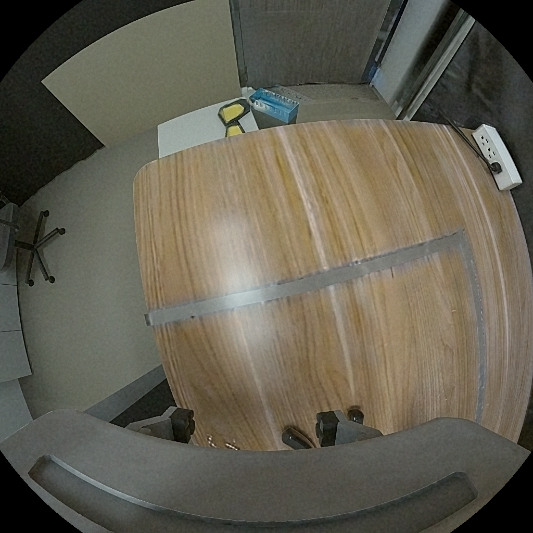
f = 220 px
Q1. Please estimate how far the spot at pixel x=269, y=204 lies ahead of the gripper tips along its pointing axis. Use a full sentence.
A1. Looking down the gripper's axis, the fingertips are behind the spot at pixel x=269, y=204 by 119 mm.

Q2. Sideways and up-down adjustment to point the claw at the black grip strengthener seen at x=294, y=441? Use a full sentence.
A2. The alignment correction needed for the black grip strengthener seen at x=294, y=441 in the tool frame is 40 mm right and 91 mm down.

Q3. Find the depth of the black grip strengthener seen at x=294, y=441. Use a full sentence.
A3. Looking through the camera, the black grip strengthener seen at x=294, y=441 is about 199 mm away.

